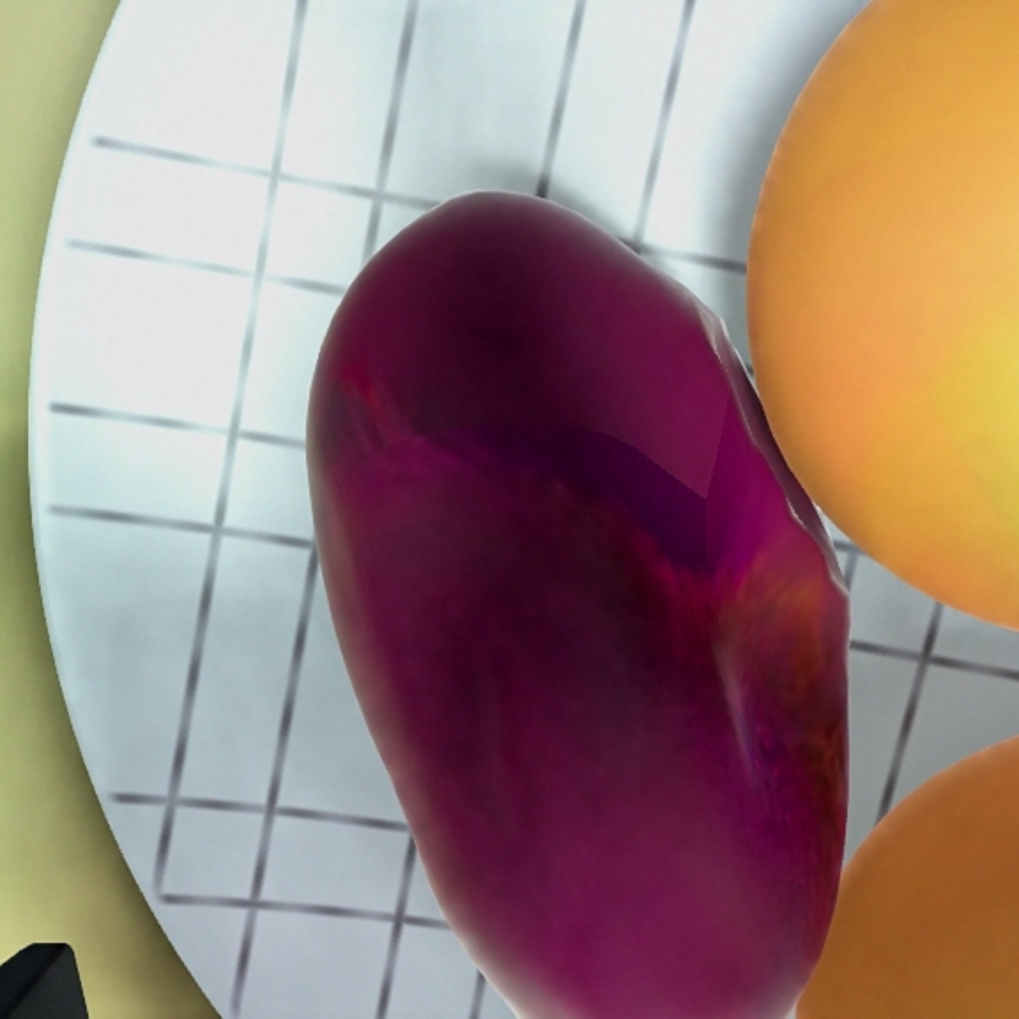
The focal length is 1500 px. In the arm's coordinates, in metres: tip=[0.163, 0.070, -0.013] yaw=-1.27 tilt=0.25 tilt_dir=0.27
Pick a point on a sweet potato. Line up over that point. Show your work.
Sweet potato: at (551, 593)
Spot straight below the gripper: (577, 821)
Error right in the image ≈ -0.002 m
Error up in the image ≈ 0.021 m
Image right, in the arm's axes = (cos(yaw), sin(yaw)) = (cos(-1.27), sin(-1.27)) = (0.296, -0.955)
Image up, in the arm's axes = (-sin(yaw), cos(yaw)) = (0.955, 0.296)
Move = error right × image right + error up × image up = -0.002 × (0.296, -0.955) + 0.021 × (0.955, 0.296) = (0.019, 0.008) m
Target = tip + move = (0.163, 0.070) + (0.019, 0.008) = (0.182, 0.078) m
Distance to move = √(0.019² + 0.008²) = 0.021 m
Lined up before moving (within 0.02 m)? 0.021 ≥ 0.02, so no
